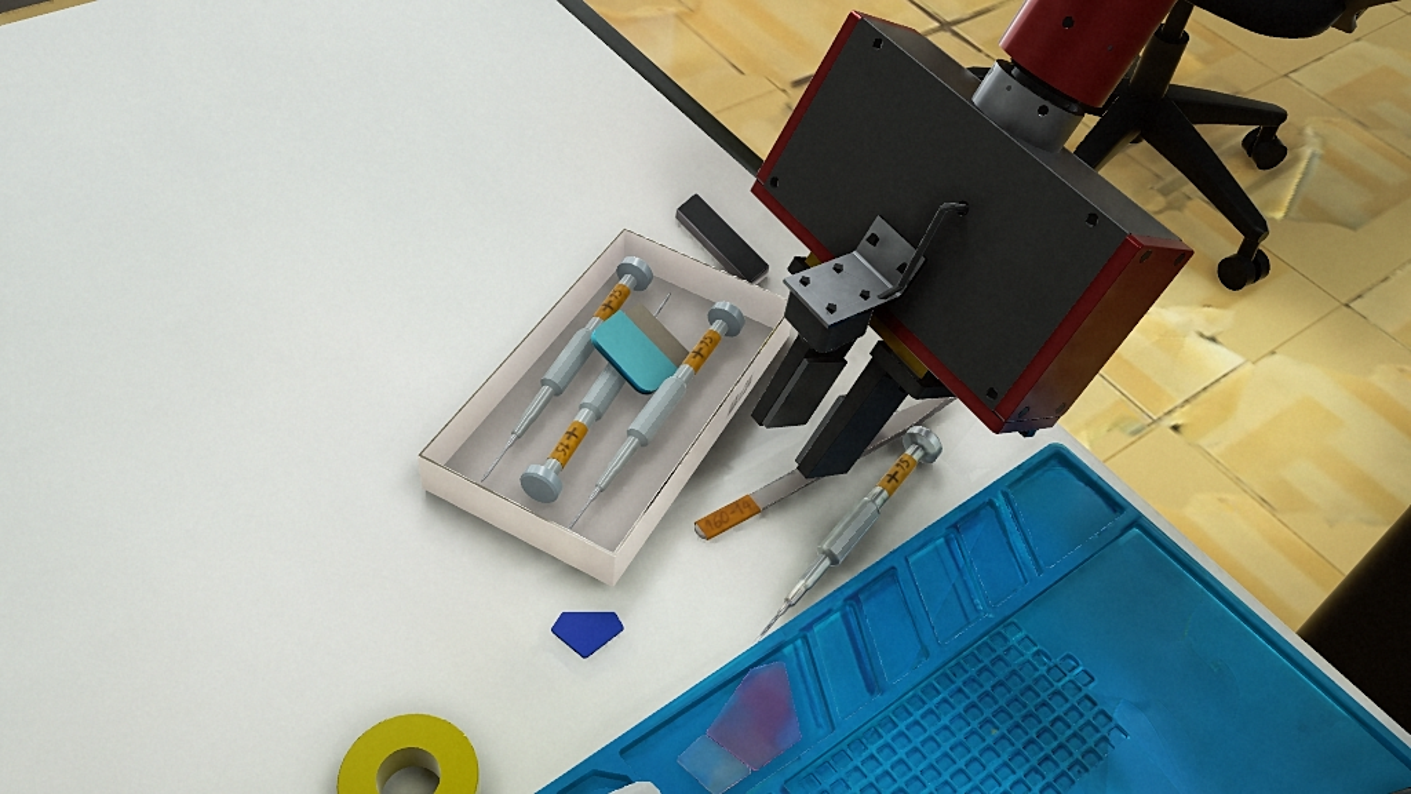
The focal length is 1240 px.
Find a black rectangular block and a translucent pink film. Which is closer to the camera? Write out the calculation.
Black rectangular block: pixel (725, 247), depth ~ 63.4 cm
Translucent pink film: pixel (761, 699), depth ~ 47.3 cm
Comparison: 47.3 < 63.4
Answer: translucent pink film
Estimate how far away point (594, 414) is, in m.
0.548
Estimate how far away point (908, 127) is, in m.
0.452
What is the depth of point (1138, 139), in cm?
182.6
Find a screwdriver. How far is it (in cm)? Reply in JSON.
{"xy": [582, 349], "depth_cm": 57.0}
